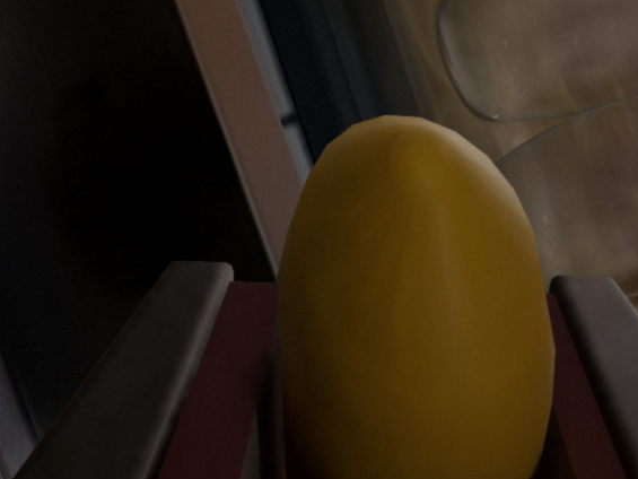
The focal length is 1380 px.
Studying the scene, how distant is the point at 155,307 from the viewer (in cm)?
6.8

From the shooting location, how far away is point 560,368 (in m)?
0.064

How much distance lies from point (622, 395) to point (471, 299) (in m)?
0.013

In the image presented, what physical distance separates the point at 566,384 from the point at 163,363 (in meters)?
0.018

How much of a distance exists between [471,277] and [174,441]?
0.014 m

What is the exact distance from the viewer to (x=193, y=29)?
52.2 centimetres

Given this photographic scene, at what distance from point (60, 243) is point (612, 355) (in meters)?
0.507

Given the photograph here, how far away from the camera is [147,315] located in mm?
67

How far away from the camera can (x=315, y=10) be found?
630mm

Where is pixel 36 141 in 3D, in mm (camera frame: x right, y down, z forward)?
(-112, -39, 552)

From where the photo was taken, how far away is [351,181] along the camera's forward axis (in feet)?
0.169

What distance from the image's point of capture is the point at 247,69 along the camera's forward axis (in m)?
0.547

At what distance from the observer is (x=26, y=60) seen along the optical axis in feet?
1.791

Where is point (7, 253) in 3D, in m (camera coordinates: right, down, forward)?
(-0.128, 0.006, 0.569)

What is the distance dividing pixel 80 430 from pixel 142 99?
48.2cm

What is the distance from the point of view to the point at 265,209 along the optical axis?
0.531 metres

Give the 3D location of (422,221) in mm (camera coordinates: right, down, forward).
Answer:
(4, -1, 48)
